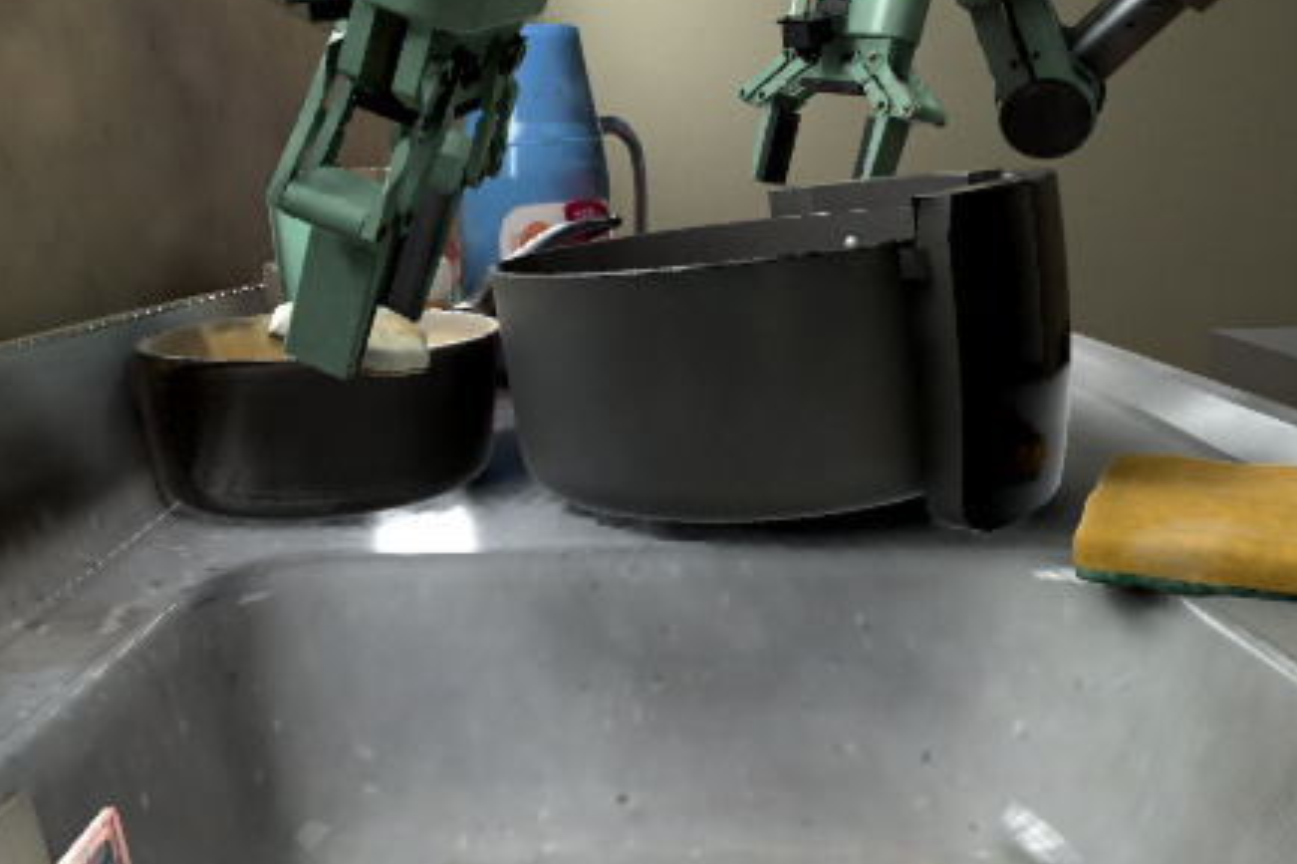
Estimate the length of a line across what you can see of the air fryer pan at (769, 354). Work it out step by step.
Physical span ≈ 22.0 cm
Edge pixels: (511, 389), (1069, 342)
Apparent span = √((1069 − 511)² + (389 − 342)²) = 560 px
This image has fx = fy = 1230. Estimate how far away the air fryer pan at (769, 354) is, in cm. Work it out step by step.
Distance = focal length × physical span / apparent span = 1230 × 22.0 / 560 = 48.3 cm
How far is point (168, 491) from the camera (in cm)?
55.6
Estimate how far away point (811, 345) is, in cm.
44.7
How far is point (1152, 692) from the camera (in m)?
0.391
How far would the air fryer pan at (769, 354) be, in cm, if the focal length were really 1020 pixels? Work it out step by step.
Distance = focal length × physical span / apparent span = 1020 × 22.0 / 560 = 40.1 cm
